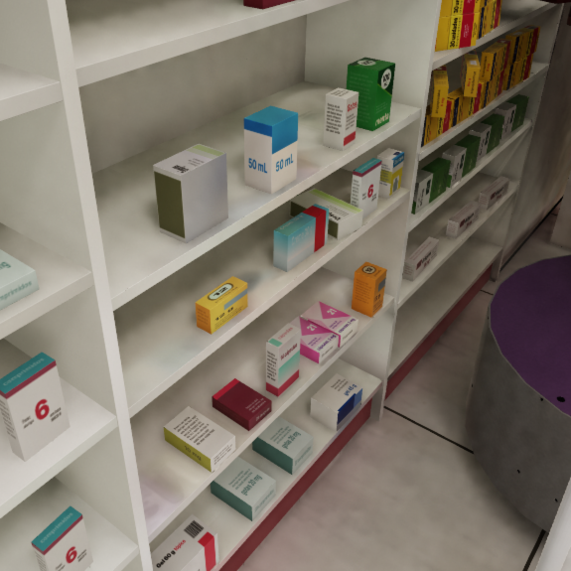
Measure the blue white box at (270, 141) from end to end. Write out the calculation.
Physical size ≈ 10.6 cm
Edges: (270, 105), (270, 193)
Apparent size = 193 - 105 = 88 px
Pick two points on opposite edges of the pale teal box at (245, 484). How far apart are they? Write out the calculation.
Physical size ≈ 7.3 cm
Edges: (231, 506), (257, 468)
Apparent size = sqrt((257 - 231)^2 + (506 - 468)^2) = 46 px
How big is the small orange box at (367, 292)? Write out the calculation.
Physical size ≈ 9.1 cm
Edges: (365, 314), (371, 264)
Apparent size = sqrt((371 - 365)^2 + (314 - 264)^2) = 50 px
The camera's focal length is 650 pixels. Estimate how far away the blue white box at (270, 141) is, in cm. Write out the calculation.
Distance from the camera = focal length * physical size / apparent size = 650 * 10.6 / 88 = 78.3 cm
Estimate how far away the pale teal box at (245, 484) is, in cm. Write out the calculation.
Distance from the camera = focal length * physical size / apparent size = 650 * 7.3 / 46 = 103.2 cm
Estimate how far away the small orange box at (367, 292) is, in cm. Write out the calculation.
Distance from the camera = focal length * physical size / apparent size = 650 * 9.1 / 50 = 118.3 cm
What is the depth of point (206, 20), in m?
0.615
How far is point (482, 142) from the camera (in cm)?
135.2
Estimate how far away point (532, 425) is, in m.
1.041
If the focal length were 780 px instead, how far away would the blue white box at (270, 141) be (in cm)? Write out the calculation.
Distance from the camera = focal length * physical size / apparent size = 780 * 10.6 / 88 = 94.0 cm
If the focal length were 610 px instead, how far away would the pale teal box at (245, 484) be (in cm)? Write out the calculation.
Distance from the camera = focal length * physical size / apparent size = 610 * 7.3 / 46 = 96.8 cm
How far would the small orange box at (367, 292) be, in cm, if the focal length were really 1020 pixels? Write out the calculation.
Distance from the camera = focal length * physical size / apparent size = 1020 * 9.1 / 50 = 185.6 cm
